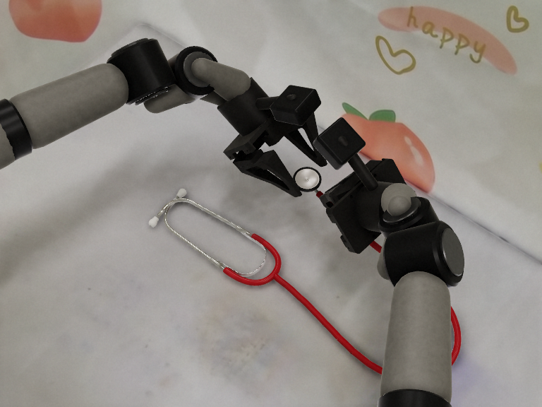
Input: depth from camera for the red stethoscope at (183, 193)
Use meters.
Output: about 1.169 m
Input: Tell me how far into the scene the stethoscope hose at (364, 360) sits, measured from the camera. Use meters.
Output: about 1.015 m
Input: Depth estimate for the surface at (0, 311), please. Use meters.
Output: about 1.094 m
